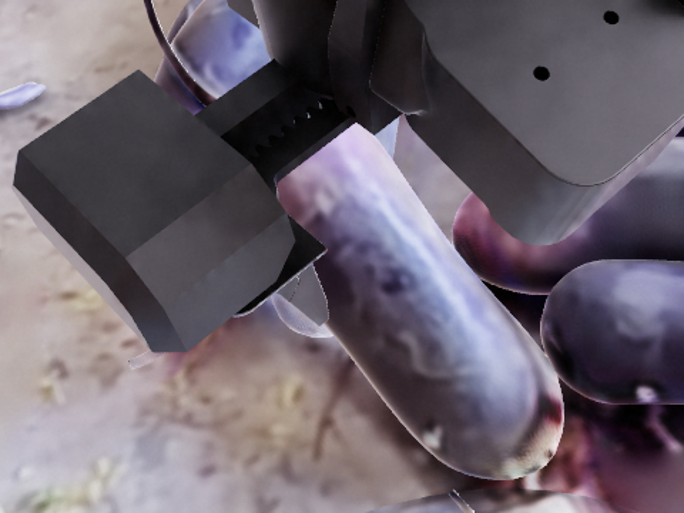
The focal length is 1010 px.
[request] Estimate the distance between the camera and pixel (17,183).
[reply] Maybe 228 mm.
[request] Depth-wise, how much farther is the small scrap near (13,100) than the purple vegetable near (607,346)?
[reply] 184 mm behind.
[request] Is pixel (114,242) set back farther from the camera than pixel (322,308)? Answer yes or no.
[reply] No.
[request] How far away from the viewer does pixel (301,91) sit?
[reply] Approximately 238 mm.
[request] What's the camera depth reading for pixel (368,191)?
[reply] The depth is 396 mm.
[request] Give an estimate of the distance between the small scrap near (13,100) and the purple vegetable near (607,346).
[reply] I get 359 mm.
